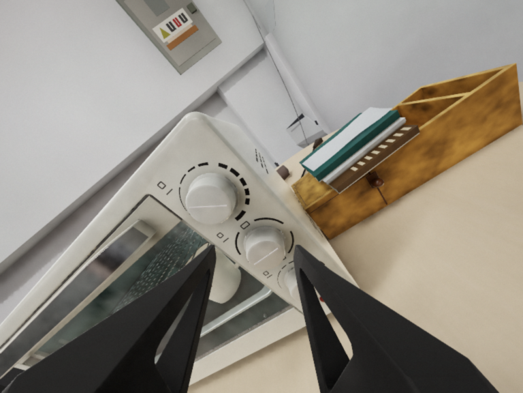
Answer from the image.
Align with the wooden box at pixel (493, 94): left or right?
=> Easy: right.
Should you shift left or right to be lined up with the white book at pixel (332, 175)?
=> For the white book at pixel (332, 175), it's right.
For this image, determine the depth of the spot at pixel (239, 248). Answer in centimetres.
=> About 14.2 cm from the camera.
Looking at the fingertips, which is closer: the spot at pixel (99, 293) or the spot at pixel (377, 228)?
=> Looks like the spot at pixel (99, 293).
On which side, left or right, of the fingers is the white rectangular sheet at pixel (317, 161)?
=> Hmm, right.
Determine the left-right offset of the spot at pixel (239, 248) from the fingertips. Answer in centimetres.
=> About 1.5 cm left, I think.
